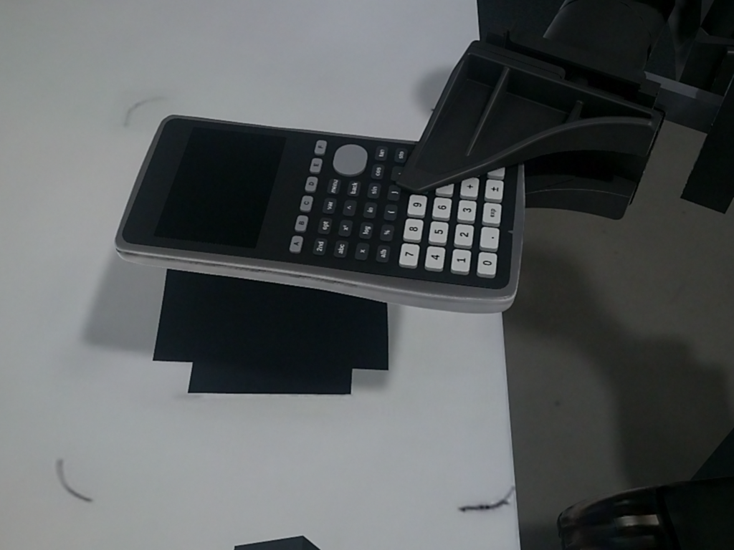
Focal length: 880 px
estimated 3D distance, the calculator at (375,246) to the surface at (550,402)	105.5 centimeters.
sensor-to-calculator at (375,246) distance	40.2 centimeters.
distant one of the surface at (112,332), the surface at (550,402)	The surface at (550,402).
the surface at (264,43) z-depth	74.0 centimeters.
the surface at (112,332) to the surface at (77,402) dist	5.2 centimeters.
